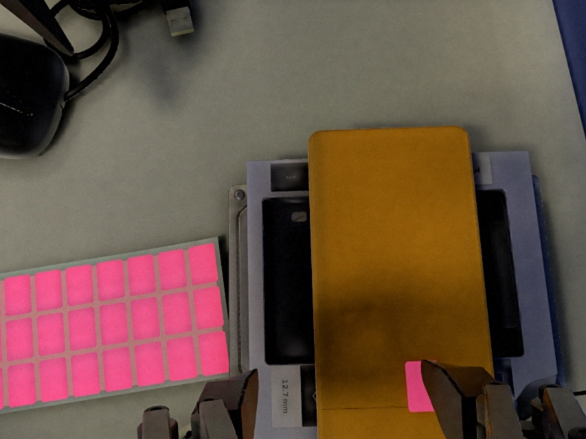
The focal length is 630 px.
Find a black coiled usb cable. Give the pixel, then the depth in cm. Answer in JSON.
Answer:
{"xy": [111, 16], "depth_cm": 33.4}

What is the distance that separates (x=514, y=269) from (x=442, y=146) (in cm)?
6.2

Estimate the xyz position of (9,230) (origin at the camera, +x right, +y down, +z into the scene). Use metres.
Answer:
(-0.141, 0.005, 0.315)

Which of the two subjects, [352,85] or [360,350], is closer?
[360,350]

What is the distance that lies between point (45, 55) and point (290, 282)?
6.66 inches

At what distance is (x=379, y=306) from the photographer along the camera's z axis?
0.831 ft

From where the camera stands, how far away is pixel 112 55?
12.89 inches

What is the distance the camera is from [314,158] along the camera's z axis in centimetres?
27.0

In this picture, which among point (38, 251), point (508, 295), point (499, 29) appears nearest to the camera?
point (508, 295)

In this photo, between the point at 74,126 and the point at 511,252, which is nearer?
the point at 511,252

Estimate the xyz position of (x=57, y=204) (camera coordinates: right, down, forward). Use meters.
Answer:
(-0.119, -0.008, 0.318)

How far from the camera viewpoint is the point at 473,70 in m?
0.330

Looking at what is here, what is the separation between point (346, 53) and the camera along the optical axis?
33.5 cm

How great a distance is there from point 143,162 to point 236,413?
0.184m

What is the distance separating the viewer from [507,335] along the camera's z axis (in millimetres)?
275

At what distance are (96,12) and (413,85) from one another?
17.4cm

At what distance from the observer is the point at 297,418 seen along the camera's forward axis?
25.8 centimetres

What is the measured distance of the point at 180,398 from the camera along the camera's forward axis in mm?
293
